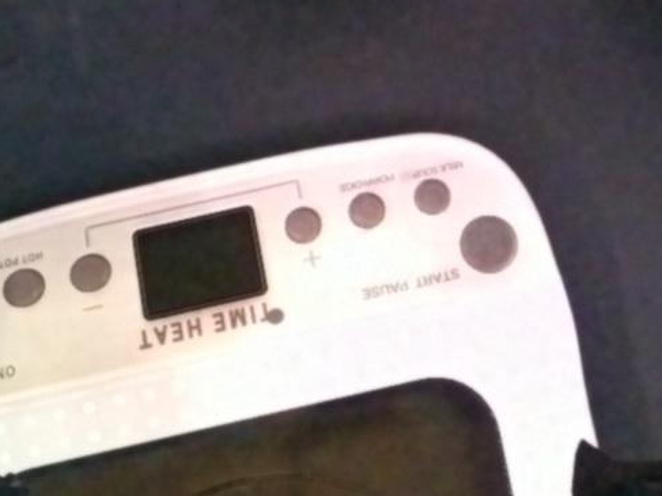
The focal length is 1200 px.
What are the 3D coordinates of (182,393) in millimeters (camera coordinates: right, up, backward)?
(-31, -31, -260)

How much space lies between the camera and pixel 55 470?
260mm

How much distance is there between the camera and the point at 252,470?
26.0 cm

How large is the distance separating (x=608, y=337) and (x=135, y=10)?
5.53 inches

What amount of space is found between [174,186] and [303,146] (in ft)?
0.124

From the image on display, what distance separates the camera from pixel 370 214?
26.5 centimetres

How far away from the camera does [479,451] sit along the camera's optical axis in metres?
0.260

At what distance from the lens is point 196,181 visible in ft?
0.888

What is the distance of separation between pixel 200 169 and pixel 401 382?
0.246 feet

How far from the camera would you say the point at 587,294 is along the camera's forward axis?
0.963 feet

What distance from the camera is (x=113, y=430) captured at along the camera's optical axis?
260mm

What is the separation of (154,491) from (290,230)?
0.062 meters

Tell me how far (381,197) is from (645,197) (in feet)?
0.233

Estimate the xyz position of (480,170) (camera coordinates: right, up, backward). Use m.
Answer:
(0.033, 0.017, -0.266)

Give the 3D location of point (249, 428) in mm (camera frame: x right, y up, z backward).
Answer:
(-17, -38, -260)

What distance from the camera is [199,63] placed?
292 millimetres

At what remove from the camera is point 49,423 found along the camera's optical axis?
0.260m
